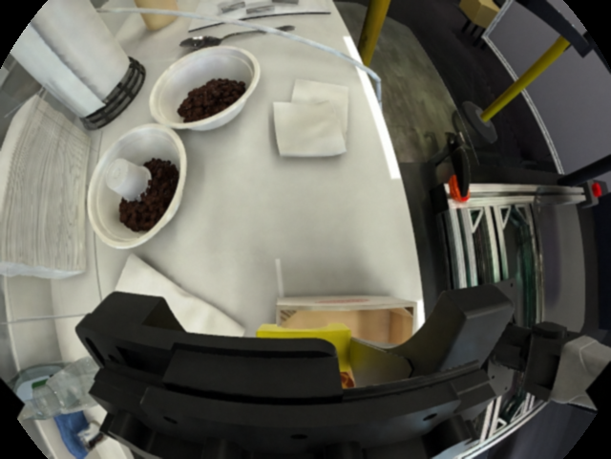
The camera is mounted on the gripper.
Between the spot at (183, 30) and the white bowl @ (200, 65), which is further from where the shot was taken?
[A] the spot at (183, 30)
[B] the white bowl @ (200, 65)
A
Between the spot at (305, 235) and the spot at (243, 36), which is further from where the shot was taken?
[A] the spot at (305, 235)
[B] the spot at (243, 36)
B
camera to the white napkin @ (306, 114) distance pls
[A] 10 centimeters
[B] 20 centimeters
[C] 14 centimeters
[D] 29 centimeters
D
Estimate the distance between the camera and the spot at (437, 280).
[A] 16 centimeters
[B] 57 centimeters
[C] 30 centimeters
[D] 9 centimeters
C
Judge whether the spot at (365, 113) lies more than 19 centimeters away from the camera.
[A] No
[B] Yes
B
